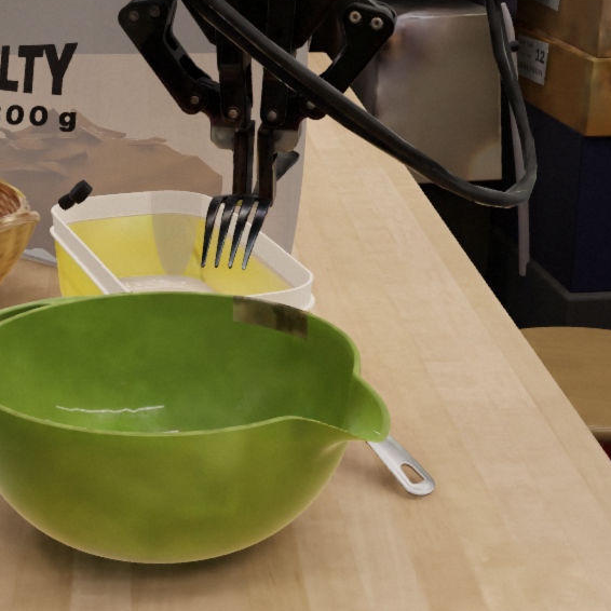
**What distance is the metal fork near 256,225 from the camera at? Reply in plain English.**
The camera is separated from the metal fork near 256,225 by 0.693 m.

**Distance from the metal fork near 256,225 to the green bowl near 157,430? Reply in plain English.**
The green bowl near 157,430 and the metal fork near 256,225 are 0.170 m apart.

**Estimate depth: the point at 117,219. Reply in plain English.**
Looking through the camera, the point at 117,219 is about 1.089 m away.

**From this vantage point, how far off is the green bowl near 157,430? Reply in plain English.**
Measured from the camera, the green bowl near 157,430 is 0.818 m away.

**How far away does the point at 364,236 sit from the point where this was shot? Reply in plain English.**
The distance from the camera to the point at 364,236 is 1.241 m.

**Is the point at 343,121 more than 1 m from where the picture was taken? (Y/N)**
N.

